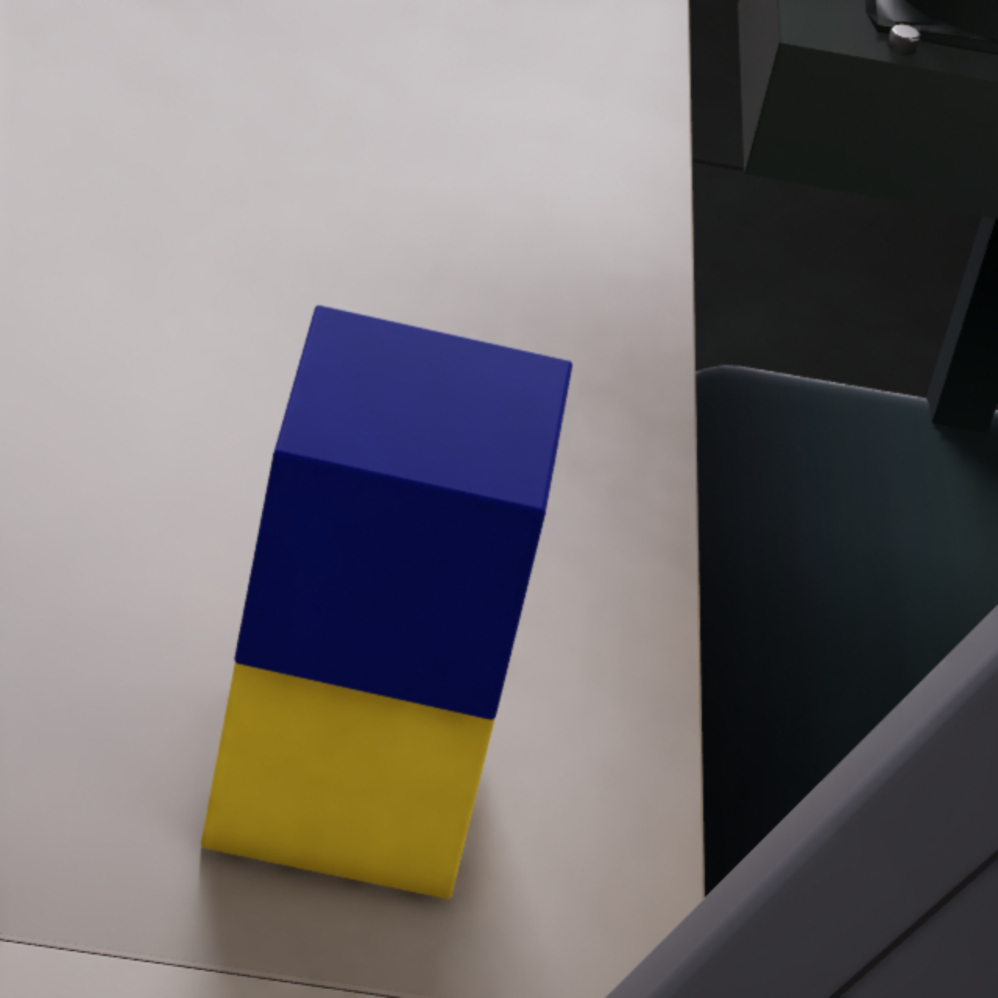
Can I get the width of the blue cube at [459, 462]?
6.0 centimeters.
